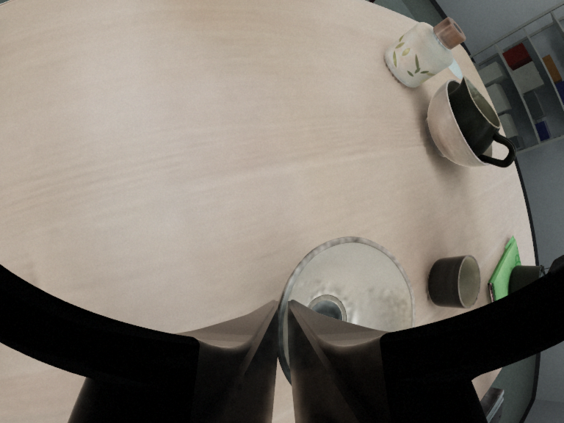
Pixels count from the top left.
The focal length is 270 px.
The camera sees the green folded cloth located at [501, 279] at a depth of 33 cm.
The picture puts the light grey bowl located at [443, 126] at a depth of 26 cm.
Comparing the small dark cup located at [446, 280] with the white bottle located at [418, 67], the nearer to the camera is the small dark cup.
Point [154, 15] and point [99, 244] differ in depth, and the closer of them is point [99, 244].
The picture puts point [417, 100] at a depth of 32 cm.
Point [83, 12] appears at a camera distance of 15 cm.
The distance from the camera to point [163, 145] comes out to 17 cm.
